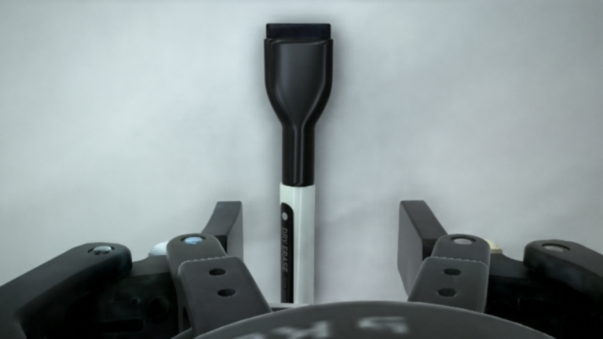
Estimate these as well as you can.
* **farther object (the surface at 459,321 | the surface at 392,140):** the surface at 392,140
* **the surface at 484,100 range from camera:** 19 centimeters
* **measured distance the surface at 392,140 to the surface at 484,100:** 3 centimeters
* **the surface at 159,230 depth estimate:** 20 centimeters
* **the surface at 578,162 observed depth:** 20 centimeters
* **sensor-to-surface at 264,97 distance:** 19 centimeters
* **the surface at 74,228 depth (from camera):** 20 centimeters
